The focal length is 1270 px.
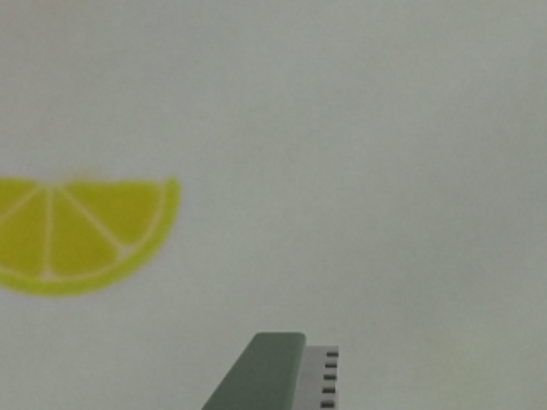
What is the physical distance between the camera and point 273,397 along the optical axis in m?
0.093

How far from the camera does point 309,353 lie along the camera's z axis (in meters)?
0.112

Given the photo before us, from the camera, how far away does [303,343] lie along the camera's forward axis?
113 millimetres

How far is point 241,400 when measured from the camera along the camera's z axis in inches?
3.64

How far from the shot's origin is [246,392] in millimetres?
95

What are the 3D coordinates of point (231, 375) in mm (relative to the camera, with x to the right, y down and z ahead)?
(-3, 13, 100)

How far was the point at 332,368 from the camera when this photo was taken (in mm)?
106

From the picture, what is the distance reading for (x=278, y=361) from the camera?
10.4 centimetres

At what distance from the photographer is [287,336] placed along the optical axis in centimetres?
11.4

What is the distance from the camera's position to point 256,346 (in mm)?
110
